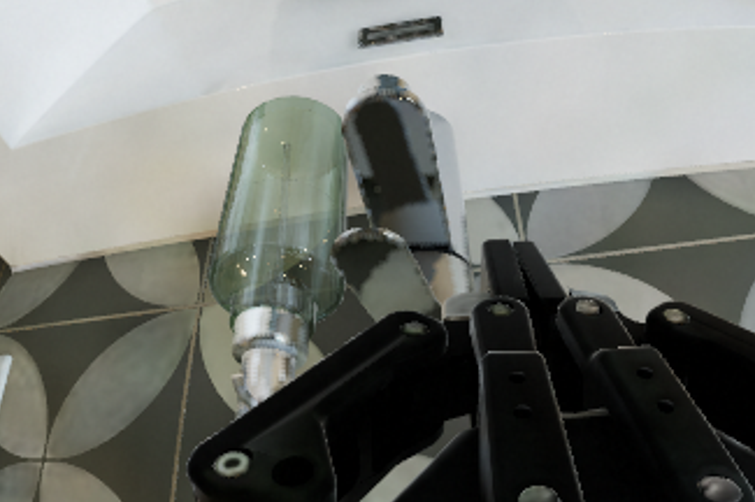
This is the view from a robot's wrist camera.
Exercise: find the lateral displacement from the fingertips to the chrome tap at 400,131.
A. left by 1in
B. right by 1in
A.
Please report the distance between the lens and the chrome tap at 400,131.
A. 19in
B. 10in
B.
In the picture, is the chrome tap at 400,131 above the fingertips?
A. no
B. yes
B.
